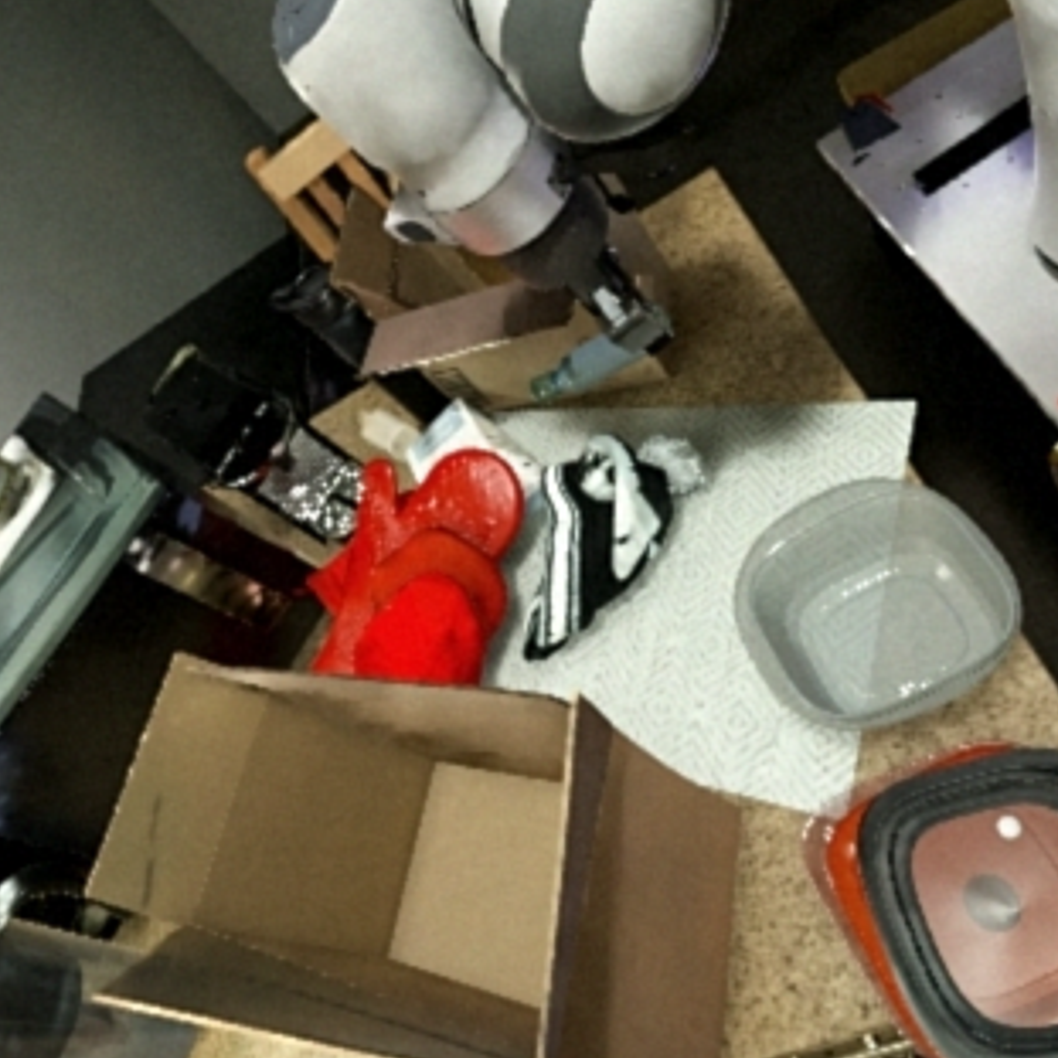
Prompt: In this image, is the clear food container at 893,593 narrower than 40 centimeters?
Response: yes

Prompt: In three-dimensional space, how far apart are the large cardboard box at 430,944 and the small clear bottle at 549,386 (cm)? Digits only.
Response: 49.7

